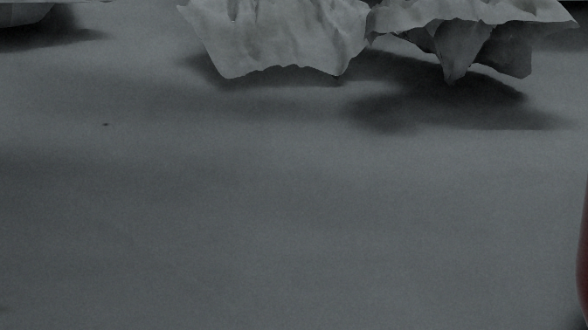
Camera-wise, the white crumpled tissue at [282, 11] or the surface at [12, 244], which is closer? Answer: The surface at [12, 244].
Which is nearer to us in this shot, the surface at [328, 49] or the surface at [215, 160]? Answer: The surface at [215, 160].
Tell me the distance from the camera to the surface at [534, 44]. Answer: 12.2 inches.
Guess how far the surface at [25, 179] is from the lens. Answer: 8.8 inches.
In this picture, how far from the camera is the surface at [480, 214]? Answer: 8.5 inches.
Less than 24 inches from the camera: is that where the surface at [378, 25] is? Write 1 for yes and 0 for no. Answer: 1
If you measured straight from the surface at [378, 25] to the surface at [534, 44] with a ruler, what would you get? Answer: 3.1 inches.
